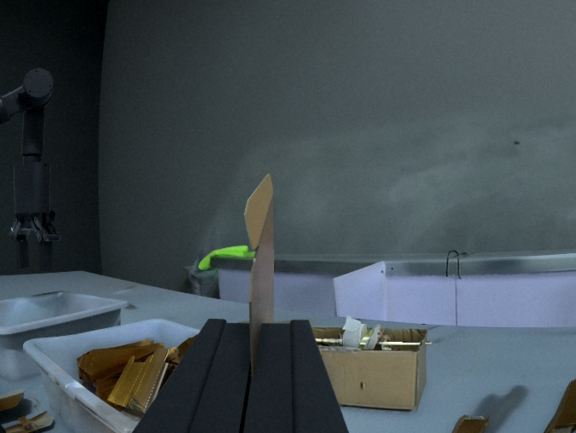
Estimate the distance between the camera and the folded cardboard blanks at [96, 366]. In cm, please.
46.0
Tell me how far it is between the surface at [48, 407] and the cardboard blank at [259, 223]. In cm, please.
53.3
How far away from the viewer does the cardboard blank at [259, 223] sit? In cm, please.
9.9
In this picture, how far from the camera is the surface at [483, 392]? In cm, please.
45.4
